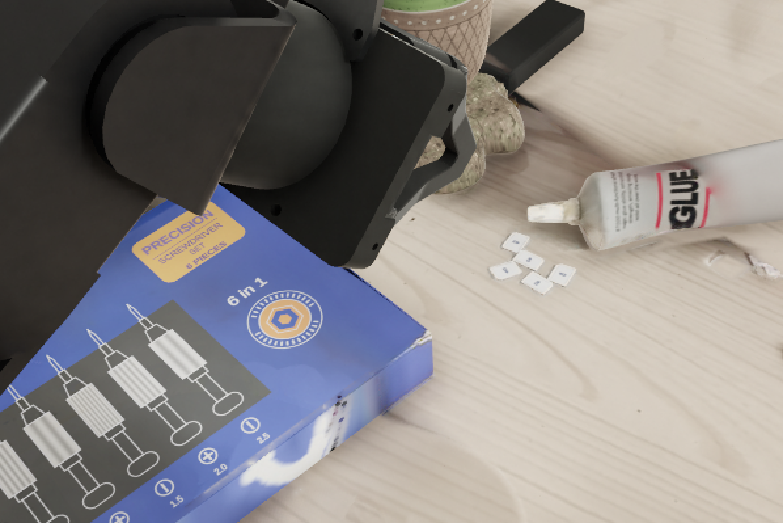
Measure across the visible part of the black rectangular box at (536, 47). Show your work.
Real size ≈ 2.9 cm
Edge pixels: (516, 23), (548, 61)
Size in pixels = √((548 - 516)² + (61 - 23)²) = 50 px
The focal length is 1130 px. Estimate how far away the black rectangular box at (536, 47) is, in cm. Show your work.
Depth = focal length · real size / size in pixels = 1130 · 2.9 / 50 = 65.5 cm
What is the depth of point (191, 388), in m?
0.479
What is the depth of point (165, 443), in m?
0.461
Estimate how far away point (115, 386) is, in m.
0.486
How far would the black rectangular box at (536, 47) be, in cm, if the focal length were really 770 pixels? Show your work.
Depth = focal length · real size / size in pixels = 770 · 2.9 / 50 = 44.7 cm
